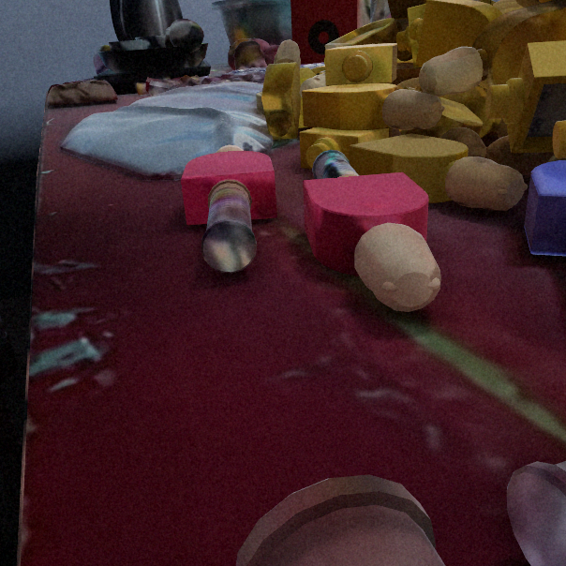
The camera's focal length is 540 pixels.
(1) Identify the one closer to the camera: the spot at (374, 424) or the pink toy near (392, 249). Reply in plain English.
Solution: Closer: the spot at (374, 424)
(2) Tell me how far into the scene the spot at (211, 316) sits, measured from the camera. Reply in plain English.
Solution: I'd estimate 199 mm.
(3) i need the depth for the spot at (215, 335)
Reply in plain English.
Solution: Roughly 186 mm from the viewpoint.
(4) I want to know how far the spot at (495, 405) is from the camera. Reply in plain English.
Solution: Approximately 146 mm.
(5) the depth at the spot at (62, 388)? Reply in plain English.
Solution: 163 mm, roughly.
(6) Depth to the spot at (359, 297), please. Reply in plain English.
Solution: 206 mm or so.
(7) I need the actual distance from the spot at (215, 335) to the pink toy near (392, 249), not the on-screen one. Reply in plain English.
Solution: The distance is about 67 mm.
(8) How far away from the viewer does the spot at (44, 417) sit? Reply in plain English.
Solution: 151 mm.
